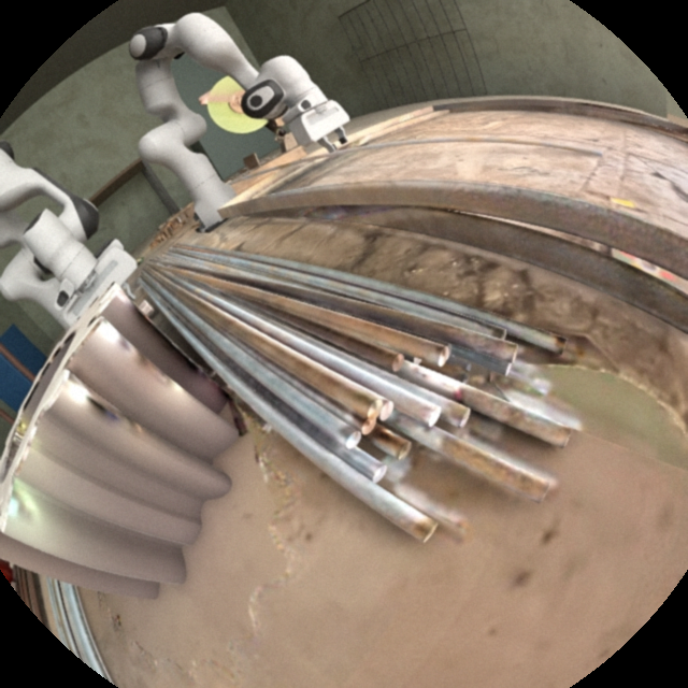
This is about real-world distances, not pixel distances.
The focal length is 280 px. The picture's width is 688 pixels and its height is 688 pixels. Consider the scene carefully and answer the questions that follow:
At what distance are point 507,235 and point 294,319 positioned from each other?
19.2 centimetres

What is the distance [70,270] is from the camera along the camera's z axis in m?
0.34

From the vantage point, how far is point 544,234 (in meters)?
0.17

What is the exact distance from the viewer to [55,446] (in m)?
0.08

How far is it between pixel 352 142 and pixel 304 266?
821mm

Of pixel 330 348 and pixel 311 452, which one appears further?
pixel 330 348

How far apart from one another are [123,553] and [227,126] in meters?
1.31

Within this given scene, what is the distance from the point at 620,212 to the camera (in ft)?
0.36

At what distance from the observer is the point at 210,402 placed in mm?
204

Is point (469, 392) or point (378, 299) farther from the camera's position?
point (378, 299)

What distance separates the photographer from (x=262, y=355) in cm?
19.8

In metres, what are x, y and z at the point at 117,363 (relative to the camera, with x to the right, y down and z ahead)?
(-0.120, 0.011, 0.117)

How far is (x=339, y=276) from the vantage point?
0.906ft

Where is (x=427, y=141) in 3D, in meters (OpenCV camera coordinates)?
(0.182, -0.442, 0.490)

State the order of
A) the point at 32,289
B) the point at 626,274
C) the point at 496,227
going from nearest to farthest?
the point at 626,274 < the point at 496,227 < the point at 32,289

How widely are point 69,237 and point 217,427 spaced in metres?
0.52

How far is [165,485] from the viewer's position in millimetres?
136

